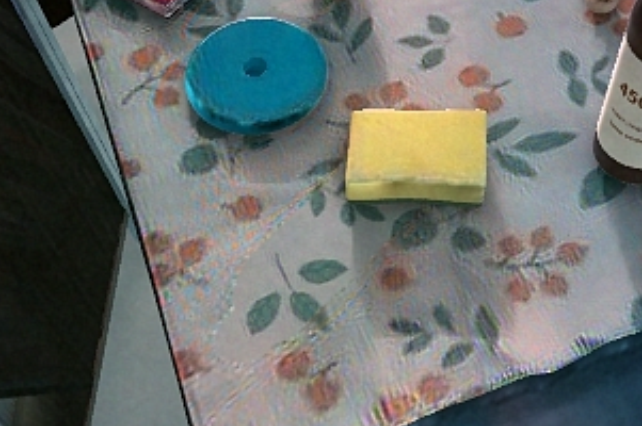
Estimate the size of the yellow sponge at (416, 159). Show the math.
True size ≈ 10.0 cm
Opposite edges: (347, 159), (486, 159)
Size in pixels = 486 - 347 = 139 px
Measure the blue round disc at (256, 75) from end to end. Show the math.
True size ≈ 11.7 cm
Opposite edges: (185, 75), (328, 75)
Size in pixels = 328 - 185 = 143 px
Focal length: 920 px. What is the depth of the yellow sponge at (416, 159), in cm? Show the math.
Distance = focal length * true size / size in pixels = 920 * 10.0 / 139 = 66.2 cm
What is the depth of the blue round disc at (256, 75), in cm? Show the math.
Distance = focal length * true size / size in pixels = 920 * 11.7 / 143 = 75.3 cm
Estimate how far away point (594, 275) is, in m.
0.64
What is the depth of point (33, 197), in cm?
110.4
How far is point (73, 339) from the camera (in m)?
1.24
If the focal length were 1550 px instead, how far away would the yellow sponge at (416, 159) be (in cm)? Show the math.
Distance = focal length * true size / size in pixels = 1550 * 10.0 / 139 = 111.5 cm
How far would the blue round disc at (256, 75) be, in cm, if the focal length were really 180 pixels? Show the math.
Distance = focal length * true size / size in pixels = 180 * 11.7 / 143 = 14.7 cm
